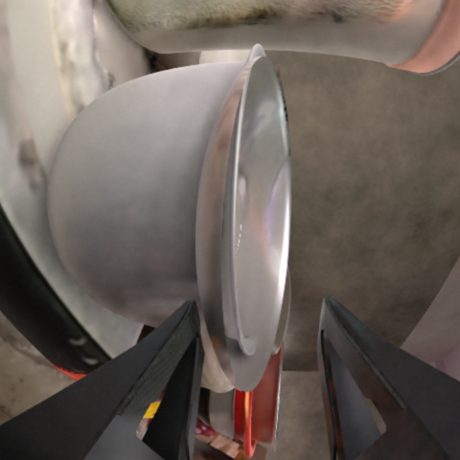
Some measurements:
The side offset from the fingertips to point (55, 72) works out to 145 millimeters left.
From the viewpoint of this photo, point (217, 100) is 116 millimeters away.
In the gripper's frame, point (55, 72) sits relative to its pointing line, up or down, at 112 millimeters up.
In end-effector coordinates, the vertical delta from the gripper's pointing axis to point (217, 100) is 73 millimeters up.
